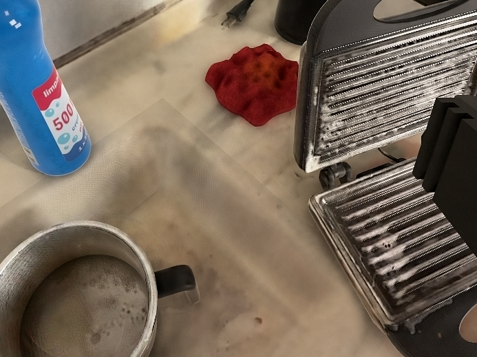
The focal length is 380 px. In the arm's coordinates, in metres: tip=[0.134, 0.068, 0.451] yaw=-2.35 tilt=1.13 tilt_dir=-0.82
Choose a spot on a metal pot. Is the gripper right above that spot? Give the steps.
Metal pot: pixel (102, 269)
Spot straight below the gripper: (188, 353)
Offset right in the picture ≈ -0.099 m
Offset up in the picture ≈ 0.077 m
Picture right, in the arm's axes = (cos(yaw), sin(yaw)) = (cos(-2.35), sin(-2.35)) = (-0.703, -0.711)
Picture up, in the arm's axes = (-sin(yaw), cos(yaw)) = (0.711, -0.703)
Move = offset right * picture right + offset up * picture up = -0.099 * (-0.703, -0.711) + 0.077 * (0.711, -0.703) = (0.124, 0.016) m
New position = tip + move = (0.134, 0.068) + (0.124, 0.016) = (0.258, 0.084) m
Length of the move = sqrt(0.124^2 + 0.016^2) = 0.125 m
Lined up (within 0.02 m)? 0.125 >= 0.02, so no
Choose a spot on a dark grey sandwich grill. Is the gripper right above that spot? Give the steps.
Dark grey sandwich grill: pixel (341, 98)
Spot straight below the gripper: (188, 353)
Offset right in the picture ≈ 0.132 m
Offset up in the picture ≈ 0.185 m
Picture right, in the arm's axes = (cos(yaw), sin(yaw)) = (cos(-2.35), sin(-2.35)) = (-0.703, -0.711)
Picture up, in the arm's axes = (-sin(yaw), cos(yaw)) = (0.711, -0.703)
Move = offset right * picture right + offset up * picture up = 0.132 * (-0.703, -0.711) + 0.185 * (0.711, -0.703) = (0.039, -0.224) m
New position = tip + move = (0.134, 0.068) + (0.039, -0.224) = (0.173, -0.156) m
Length of the move = sqrt(0.039^2 + (-0.224)^2) = 0.227 m
Lined up (within 0.02 m)? 0.227 >= 0.02, so no
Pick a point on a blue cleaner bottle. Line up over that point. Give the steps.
Blue cleaner bottle: pixel (5, 39)
Spot straight below the gripper: (188, 353)
Offset right in the picture ≈ -0.135 m
Offset up in the picture ≈ 0.170 m
Picture right, in the arm's axes = (cos(yaw), sin(yaw)) = (cos(-2.35), sin(-2.35)) = (-0.703, -0.711)
Picture up, in the arm's axes = (-sin(yaw), cos(yaw)) = (0.711, -0.703)
Move = offset right * picture right + offset up * picture up = -0.135 * (-0.703, -0.711) + 0.170 * (0.711, -0.703) = (0.216, -0.024) m
New position = tip + move = (0.134, 0.068) + (0.216, -0.024) = (0.350, 0.044) m
Length of the move = sqrt(0.216^2 + (-0.024)^2) = 0.217 m
Lined up before moving (within 0.02 m)? 0.217 >= 0.02, so no
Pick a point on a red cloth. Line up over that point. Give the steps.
Red cloth: pixel (259, 76)
Spot straight below the gripper: (188, 353)
Offset right in the picture ≈ 0.082 m
Offset up in the picture ≈ 0.303 m
Picture right, in the arm's axes = (cos(yaw), sin(yaw)) = (cos(-2.35), sin(-2.35)) = (-0.703, -0.711)
Picture up, in the arm's axes = (-sin(yaw), cos(yaw)) = (0.711, -0.703)
Move = offset right * picture right + offset up * picture up = 0.082 * (-0.703, -0.711) + 0.303 * (0.711, -0.703) = (0.158, -0.271) m
New position = tip + move = (0.134, 0.068) + (0.158, -0.271) = (0.292, -0.203) m
Length of the move = sqrt(0.158^2 + (-0.271)^2) = 0.314 m
Lined up before moving (within 0.02 m)? 0.314 >= 0.02, so no
